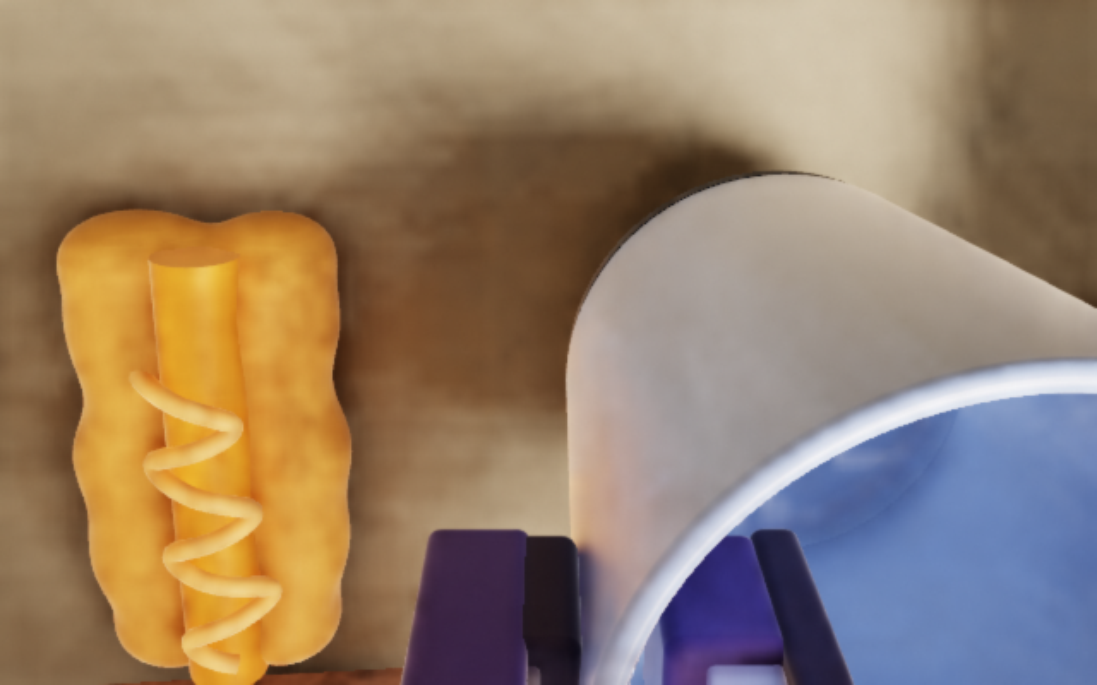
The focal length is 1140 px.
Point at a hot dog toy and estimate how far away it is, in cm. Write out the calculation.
Location: (146, 295)
Edge pixels: (73, 456), (349, 434)
Size in pixels = sqrt((349 - 73)^2 + (456 - 434)^2) = 277 px
True size ≈ 5.3 cm
Depth = focal length * true size / size in pixels = 1140 * 5.3 / 277 = 21.8 cm
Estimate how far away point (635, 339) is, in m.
0.145
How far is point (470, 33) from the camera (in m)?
0.213
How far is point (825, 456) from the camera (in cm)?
9.4
